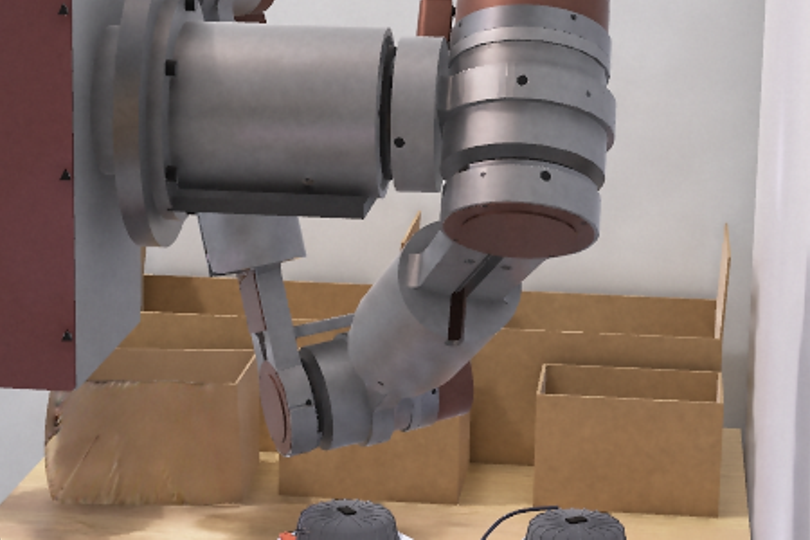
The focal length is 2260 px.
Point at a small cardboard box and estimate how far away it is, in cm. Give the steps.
Location: (656, 461)
Edges: (534, 435), (721, 445)
Span in pixels = sqrt((721 - 534)^2 + (445 - 435)^2) = 187 px
Physical span: about 15.9 cm
Depth = focal length * physical span / span in pixels = 2260 * 15.9 / 187 = 192.2 cm
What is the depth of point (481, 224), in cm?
130.3
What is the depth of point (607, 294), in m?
2.191
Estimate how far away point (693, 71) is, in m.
2.137
